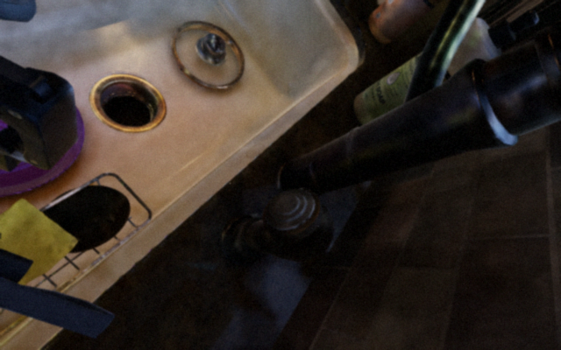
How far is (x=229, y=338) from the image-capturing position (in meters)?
0.219

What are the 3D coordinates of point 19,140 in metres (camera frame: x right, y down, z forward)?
(-0.155, -0.021, 0.149)

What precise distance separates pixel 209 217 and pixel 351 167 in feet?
0.449

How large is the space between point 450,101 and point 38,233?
32.1cm

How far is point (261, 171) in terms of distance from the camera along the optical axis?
0.282 metres

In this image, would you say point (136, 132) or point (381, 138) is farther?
point (136, 132)

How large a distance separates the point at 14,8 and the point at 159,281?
0.187 m

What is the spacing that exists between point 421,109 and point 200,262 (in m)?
0.209

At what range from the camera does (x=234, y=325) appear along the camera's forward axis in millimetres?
224

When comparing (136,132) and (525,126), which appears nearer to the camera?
(525,126)

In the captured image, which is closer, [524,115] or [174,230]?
[524,115]

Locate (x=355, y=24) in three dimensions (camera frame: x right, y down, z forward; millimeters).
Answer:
(147, -296, 491)

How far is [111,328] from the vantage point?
179 millimetres

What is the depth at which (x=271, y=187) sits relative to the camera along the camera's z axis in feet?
0.928

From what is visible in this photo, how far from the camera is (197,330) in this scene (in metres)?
0.208

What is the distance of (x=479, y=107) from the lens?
129 mm

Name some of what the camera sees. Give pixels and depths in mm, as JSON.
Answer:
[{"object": "dark faucet", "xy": [490, 118], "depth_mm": 129}, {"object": "sink side sprayer", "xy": [287, 216], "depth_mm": 136}, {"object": "sink drain", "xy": [138, 97], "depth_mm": 496}, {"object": "sink stopper", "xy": [193, 56], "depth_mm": 500}]

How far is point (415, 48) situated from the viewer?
2.008ft
